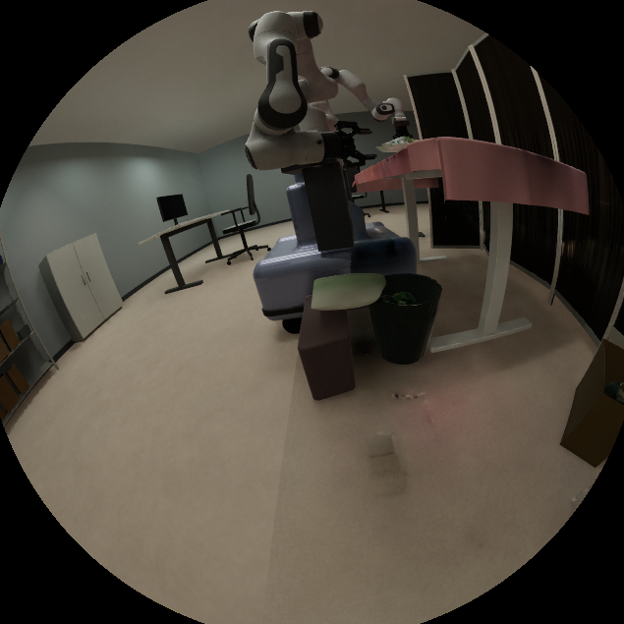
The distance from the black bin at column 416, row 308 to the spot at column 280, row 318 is 61.2 centimeters.
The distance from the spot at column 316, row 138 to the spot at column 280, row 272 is 57.4 centimeters.
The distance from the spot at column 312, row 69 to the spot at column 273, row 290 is 91.8 centimeters.
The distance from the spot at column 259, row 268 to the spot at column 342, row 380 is 56.0 centimeters.
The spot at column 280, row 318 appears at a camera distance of 104.1 centimeters.
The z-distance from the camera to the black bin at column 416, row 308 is 64.2 centimeters.
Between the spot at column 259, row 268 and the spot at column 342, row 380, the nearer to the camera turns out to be the spot at column 342, row 380.
